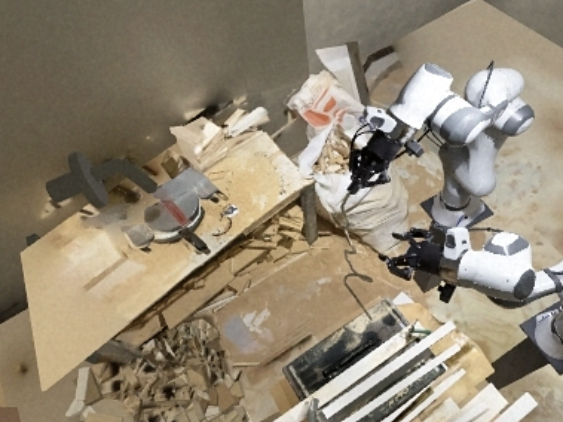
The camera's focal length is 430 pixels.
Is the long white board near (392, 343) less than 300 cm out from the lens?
Yes
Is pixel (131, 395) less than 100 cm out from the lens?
No
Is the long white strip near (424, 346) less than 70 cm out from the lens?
No
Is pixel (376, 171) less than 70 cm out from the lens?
No
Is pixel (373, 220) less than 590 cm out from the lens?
Yes
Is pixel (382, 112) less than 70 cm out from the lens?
No
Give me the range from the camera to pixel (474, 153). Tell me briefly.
Maybe 147 cm.
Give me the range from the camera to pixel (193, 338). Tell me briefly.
Somewhere near 254 cm.
